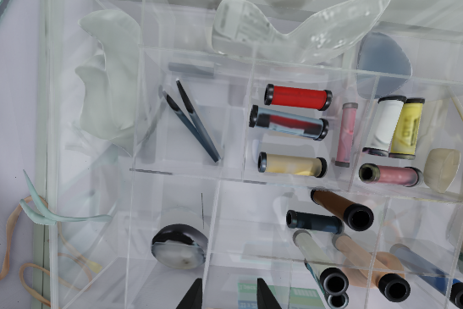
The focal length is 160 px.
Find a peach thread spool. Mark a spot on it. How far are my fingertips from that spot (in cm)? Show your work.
Where the fingertips would meet: at (229, 286), depth ~ 9.1 cm
Peach thread spool: at (400, 290), depth ~ 11.2 cm
Ahead = object depth - fingertip depth = 11.2 - 9.1 = 2.1 cm
Right of the fingertips ~ 12.1 cm
Down from the fingertips ~ 2.0 cm
Total distance = sqrt(ahead**2 + right**2 + down**2) = sqrt(2.1**2 + 12.1**2 + 2.0**2) = 12.4 cm
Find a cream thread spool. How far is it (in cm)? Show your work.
Position in the image: (324, 274)
Opposite edges: (320, 282), (340, 270)
Size in the image = sqrt((340 - 320)**2 + (282 - 270)**2) = 23 px
Real size ~ 1.7 cm
Depth = focal length * real size / size in the image = 160 * 1.7 / 23 = 11.8 cm
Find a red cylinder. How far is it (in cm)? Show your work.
Position in the image: (297, 96)
Opposite edges: (265, 94), (331, 100)
Size in the image = sqrt((331 - 265)**2 + (100 - 94)**2) = 66 px
Real size ~ 5.7 cm
Depth = focal length * real size / size in the image = 160 * 5.7 / 66 = 13.8 cm
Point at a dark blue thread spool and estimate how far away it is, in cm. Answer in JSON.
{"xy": [313, 222], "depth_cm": 14.8}
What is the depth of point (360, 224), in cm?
11.1
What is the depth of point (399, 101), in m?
0.138
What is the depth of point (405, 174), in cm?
14.2
